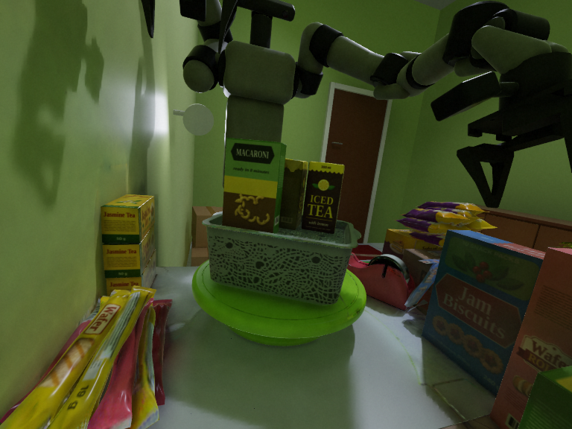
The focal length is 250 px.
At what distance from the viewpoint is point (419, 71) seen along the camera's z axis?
460 mm

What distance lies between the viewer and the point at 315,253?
357 mm

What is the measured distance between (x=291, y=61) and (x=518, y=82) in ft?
1.88

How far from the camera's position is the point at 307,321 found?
1.123 ft

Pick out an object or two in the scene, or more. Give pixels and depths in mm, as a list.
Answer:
- lattice basket [246,257]: 382 mm
- perforated plastic container [351,232]: 431 mm
- tea box [135,259]: 422 mm

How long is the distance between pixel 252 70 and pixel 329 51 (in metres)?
0.21

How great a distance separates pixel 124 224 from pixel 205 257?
1575 millimetres

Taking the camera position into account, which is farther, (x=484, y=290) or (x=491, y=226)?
(x=491, y=226)

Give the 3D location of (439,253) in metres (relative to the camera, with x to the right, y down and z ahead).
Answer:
(0.358, 0.091, 0.582)

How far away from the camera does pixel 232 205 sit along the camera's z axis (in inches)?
15.92

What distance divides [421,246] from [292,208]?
37.8 centimetres

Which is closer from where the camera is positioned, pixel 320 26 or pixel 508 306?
pixel 508 306

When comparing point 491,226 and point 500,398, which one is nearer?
point 500,398

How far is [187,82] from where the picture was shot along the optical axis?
2.174ft

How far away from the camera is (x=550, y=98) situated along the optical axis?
22.7 cm

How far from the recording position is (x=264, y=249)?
37.3 cm

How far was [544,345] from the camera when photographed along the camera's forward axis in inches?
10.13

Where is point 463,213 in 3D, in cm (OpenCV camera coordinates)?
(42.9, -0.3, 60.2)
